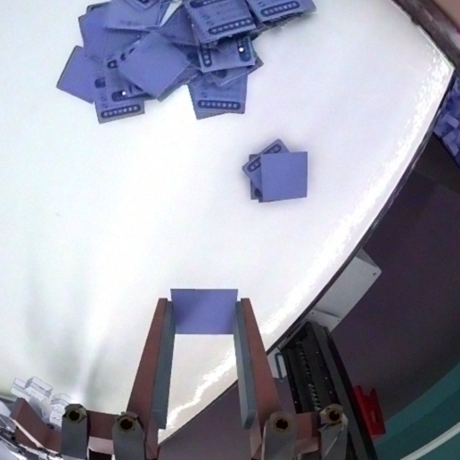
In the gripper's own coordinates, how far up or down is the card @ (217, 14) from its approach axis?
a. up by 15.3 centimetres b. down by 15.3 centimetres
a
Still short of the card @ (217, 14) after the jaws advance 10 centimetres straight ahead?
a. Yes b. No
b
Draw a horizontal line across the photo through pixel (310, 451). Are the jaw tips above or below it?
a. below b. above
b
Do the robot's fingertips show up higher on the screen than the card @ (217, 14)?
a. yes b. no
b
